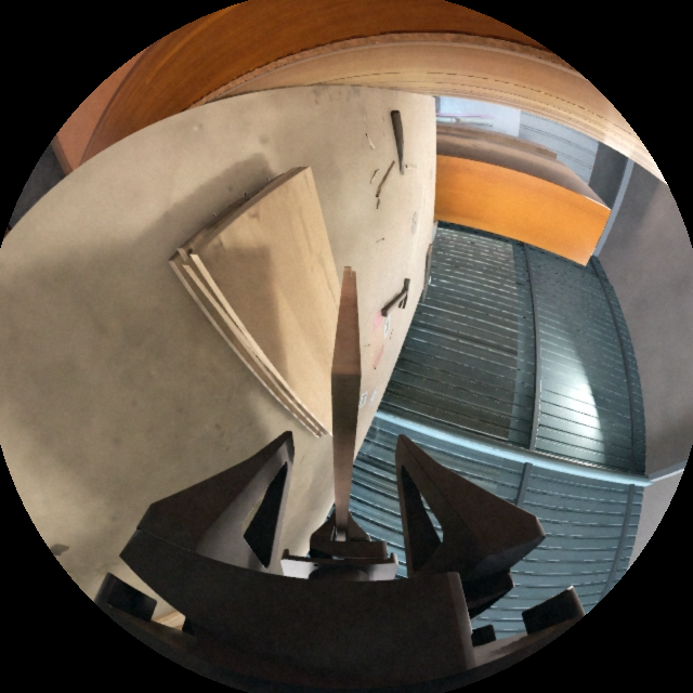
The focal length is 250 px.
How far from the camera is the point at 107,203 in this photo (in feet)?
0.276

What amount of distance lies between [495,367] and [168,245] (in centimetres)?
175.6

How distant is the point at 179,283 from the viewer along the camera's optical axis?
0.162 m

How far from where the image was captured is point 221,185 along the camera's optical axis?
0.162 meters

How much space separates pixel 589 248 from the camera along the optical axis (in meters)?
0.964

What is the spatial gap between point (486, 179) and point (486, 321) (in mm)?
1032

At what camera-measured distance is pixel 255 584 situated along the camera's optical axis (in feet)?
0.090

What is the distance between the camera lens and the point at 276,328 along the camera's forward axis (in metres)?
0.237

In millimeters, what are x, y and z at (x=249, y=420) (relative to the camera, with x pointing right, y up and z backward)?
(-127, -97, -298)

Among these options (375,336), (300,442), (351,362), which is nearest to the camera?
(351,362)

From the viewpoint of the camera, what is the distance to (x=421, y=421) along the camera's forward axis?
1.250 m

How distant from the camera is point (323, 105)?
217 mm

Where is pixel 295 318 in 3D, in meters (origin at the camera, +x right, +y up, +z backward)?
(-0.055, 0.030, -0.262)

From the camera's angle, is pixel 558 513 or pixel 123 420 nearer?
pixel 123 420

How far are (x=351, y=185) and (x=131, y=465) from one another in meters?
0.476

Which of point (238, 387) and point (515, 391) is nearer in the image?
point (238, 387)

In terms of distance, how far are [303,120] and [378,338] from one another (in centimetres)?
67.2
